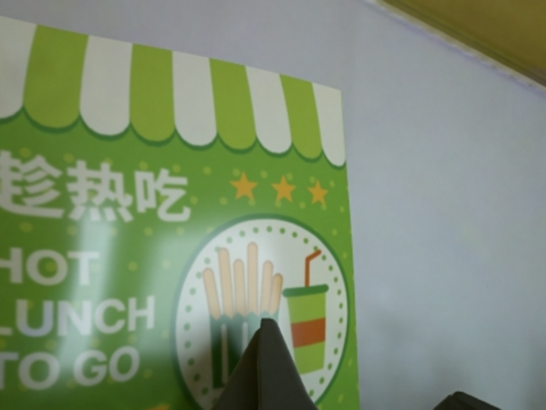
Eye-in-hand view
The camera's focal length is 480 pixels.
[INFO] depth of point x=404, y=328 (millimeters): 238
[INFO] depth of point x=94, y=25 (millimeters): 186
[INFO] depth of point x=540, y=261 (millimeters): 300
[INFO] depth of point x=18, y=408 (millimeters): 94
